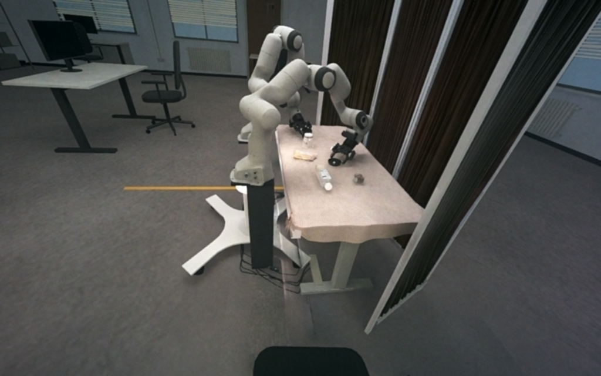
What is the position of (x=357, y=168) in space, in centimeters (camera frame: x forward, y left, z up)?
(137.4, -34.4, 11.8)

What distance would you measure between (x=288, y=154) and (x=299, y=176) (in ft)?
0.877

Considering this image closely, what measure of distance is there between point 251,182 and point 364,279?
3.234 feet

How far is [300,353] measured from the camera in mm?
778

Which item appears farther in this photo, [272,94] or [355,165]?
[355,165]

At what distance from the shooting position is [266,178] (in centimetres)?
115.3

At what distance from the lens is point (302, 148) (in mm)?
1537

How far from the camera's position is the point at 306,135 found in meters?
1.513

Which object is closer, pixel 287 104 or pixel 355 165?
pixel 355 165

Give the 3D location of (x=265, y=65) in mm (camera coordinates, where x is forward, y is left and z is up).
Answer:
(1325, 202, 709)

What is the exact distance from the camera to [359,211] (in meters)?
1.034

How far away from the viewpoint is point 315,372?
0.739 meters

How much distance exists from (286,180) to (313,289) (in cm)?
72.2

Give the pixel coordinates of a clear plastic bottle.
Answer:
(321,173)

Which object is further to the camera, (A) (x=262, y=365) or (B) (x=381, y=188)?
(B) (x=381, y=188)

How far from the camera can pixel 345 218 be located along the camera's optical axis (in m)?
0.987

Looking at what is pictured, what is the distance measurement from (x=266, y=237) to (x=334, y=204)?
1.747ft

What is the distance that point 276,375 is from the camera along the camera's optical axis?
0.723 meters
